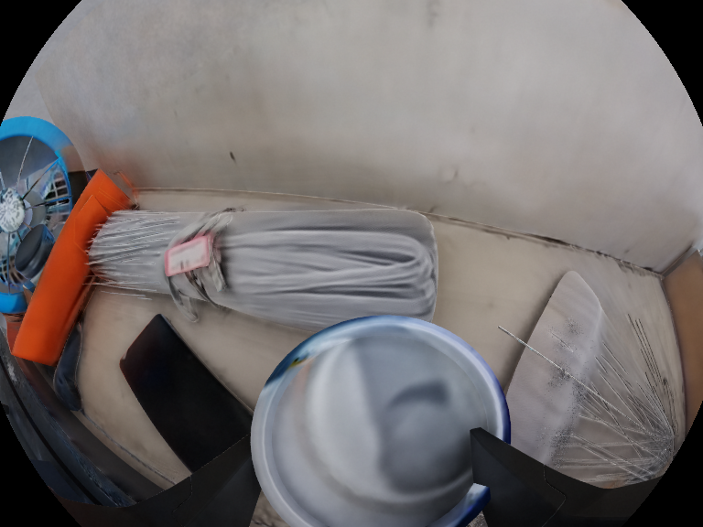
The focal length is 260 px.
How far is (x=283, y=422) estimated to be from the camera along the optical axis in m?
0.07

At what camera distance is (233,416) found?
0.485ft

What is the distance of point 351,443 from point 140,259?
0.21 meters

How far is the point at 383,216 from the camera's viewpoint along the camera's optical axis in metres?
0.17

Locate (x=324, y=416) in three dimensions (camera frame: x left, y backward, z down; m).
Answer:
(0.009, -0.077, 0.052)

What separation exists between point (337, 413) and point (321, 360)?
0.78 inches

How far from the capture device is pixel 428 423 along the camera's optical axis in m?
0.07

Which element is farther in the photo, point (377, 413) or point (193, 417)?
point (193, 417)

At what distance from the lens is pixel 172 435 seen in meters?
0.13

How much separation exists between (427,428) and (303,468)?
0.143 feet

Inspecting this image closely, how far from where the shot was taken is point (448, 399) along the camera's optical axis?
0.261 ft

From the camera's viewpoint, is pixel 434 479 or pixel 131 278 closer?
pixel 434 479

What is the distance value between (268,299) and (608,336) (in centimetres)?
31.3

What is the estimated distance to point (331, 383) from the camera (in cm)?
8.4

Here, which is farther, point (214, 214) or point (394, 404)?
point (214, 214)

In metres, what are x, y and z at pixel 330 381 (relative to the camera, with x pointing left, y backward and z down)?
(0.007, -0.084, 0.042)

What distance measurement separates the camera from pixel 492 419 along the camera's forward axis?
0.07 m
